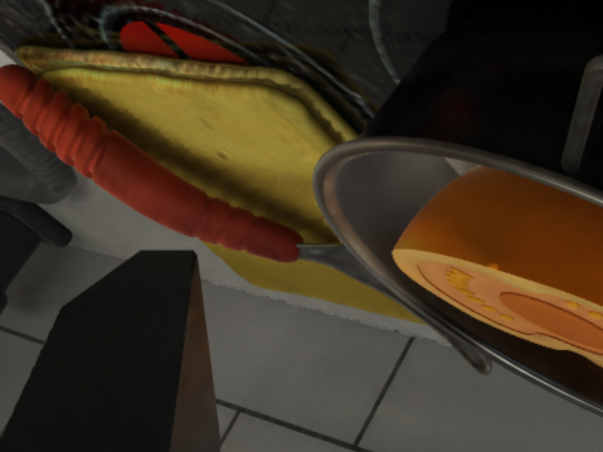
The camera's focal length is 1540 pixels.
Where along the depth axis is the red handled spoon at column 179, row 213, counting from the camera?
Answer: The red handled spoon at column 179, row 213 appears at a camera distance of 34.5 centimeters.
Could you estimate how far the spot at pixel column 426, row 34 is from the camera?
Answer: The camera sees the spot at pixel column 426, row 34 at a depth of 25.1 centimeters.
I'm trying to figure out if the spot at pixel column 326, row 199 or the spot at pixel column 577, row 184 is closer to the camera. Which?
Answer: For the spot at pixel column 326, row 199 versus the spot at pixel column 577, row 184, closer to the camera is the spot at pixel column 577, row 184.
